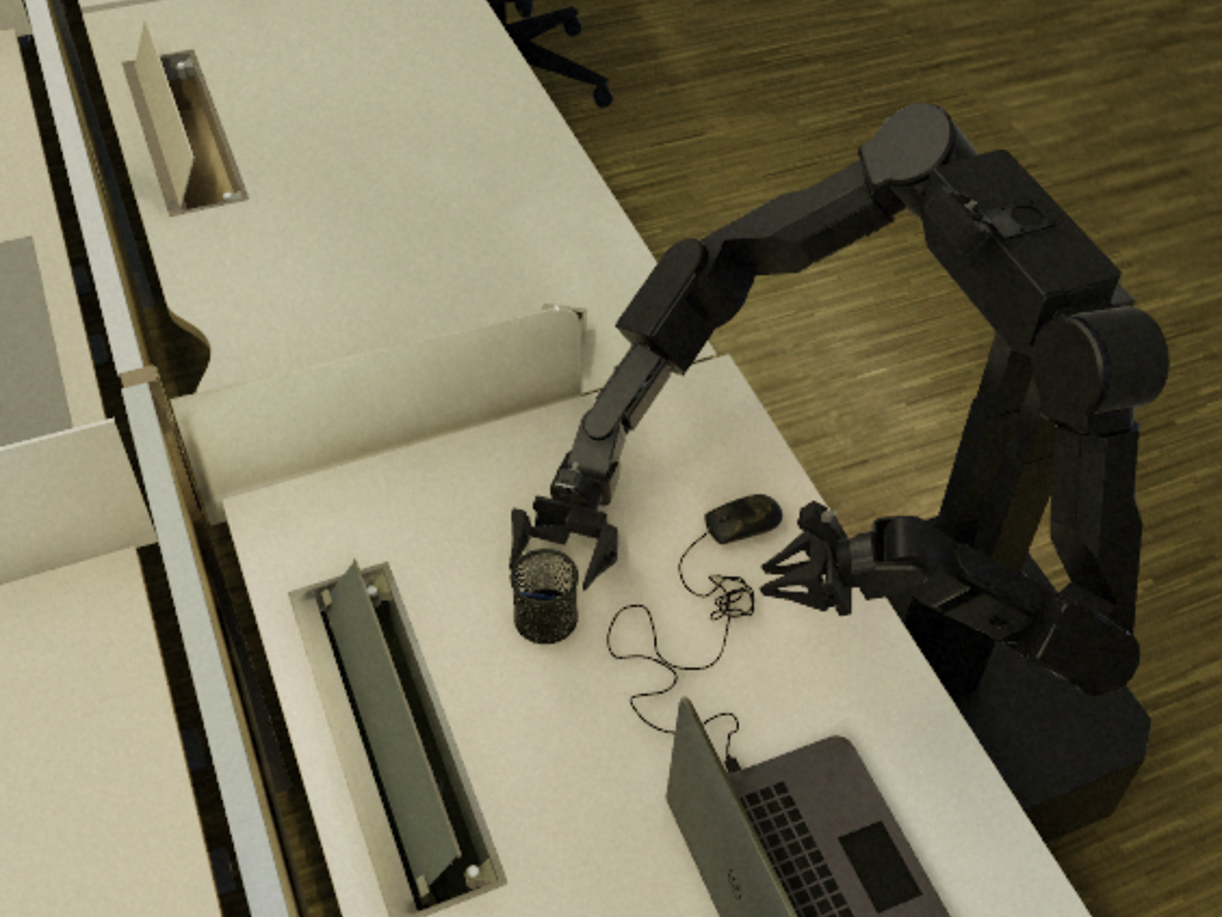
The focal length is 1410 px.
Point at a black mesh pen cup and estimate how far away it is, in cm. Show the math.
Location: (557, 616)
Endpoints: (514, 596), (575, 596)
Size in pixels = 575 - 514 = 61 px
True size ~ 7.9 cm
Distance = focal length * true size / size in pixels = 1410 * 7.9 / 61 = 182.6 cm
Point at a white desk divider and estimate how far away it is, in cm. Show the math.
Location: (349, 423)
Endpoints: (190, 462), (582, 364)
Size in pixels = sqrt((582 - 190)**2 + (462 - 364)**2) = 404 px
True size ~ 57.2 cm
Distance = focal length * true size / size in pixels = 1410 * 57.2 / 404 = 199.6 cm
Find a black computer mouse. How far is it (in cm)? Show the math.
Location: (752, 517)
Endpoints: (706, 528), (781, 507)
Size in pixels = sqrt((781 - 706)**2 + (528 - 507)**2) = 78 px
True size ~ 11.1 cm
Distance = focal length * true size / size in pixels = 1410 * 11.1 / 78 = 200.7 cm
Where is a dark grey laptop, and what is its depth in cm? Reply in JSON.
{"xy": [811, 859], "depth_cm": 165.8}
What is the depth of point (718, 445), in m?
2.11
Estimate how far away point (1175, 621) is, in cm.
295.6
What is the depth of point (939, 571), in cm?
157.8
